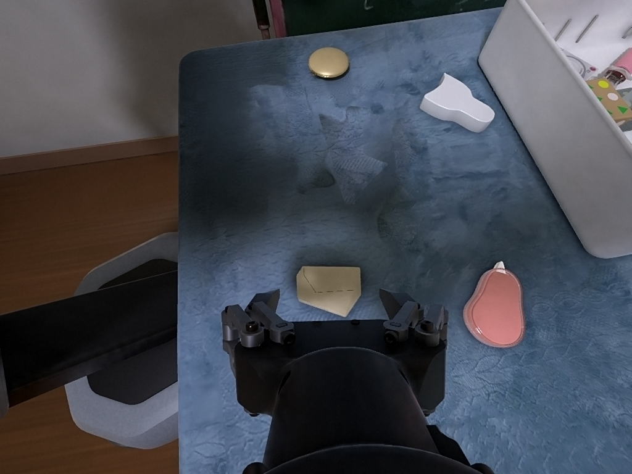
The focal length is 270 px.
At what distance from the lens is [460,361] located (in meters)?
0.249

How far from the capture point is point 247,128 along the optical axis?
13.65 inches

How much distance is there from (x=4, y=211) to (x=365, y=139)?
1.555 metres

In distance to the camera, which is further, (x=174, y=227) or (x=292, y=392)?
(x=174, y=227)

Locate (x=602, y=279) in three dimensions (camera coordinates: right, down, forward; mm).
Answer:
(295, 43, 273)

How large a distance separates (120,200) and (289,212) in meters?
1.129

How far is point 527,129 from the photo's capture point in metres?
0.317

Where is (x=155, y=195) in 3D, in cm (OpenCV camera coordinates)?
(-67.1, -17.2, 111.2)

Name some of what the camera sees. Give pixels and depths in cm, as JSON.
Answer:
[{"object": "round case", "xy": [339, 62], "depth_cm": 36.2}, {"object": "pink correction tape", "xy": [499, 324], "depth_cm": 24.5}]

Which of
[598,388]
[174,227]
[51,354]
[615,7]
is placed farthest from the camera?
[174,227]

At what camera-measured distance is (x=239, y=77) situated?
0.379 meters

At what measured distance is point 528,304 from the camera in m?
0.266

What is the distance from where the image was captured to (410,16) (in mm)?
547

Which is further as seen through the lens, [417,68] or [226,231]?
[417,68]

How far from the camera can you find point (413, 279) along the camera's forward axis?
276 millimetres

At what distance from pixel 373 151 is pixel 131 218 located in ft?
3.637

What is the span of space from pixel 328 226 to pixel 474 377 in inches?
7.89

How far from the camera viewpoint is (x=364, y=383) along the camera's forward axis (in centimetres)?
7.2
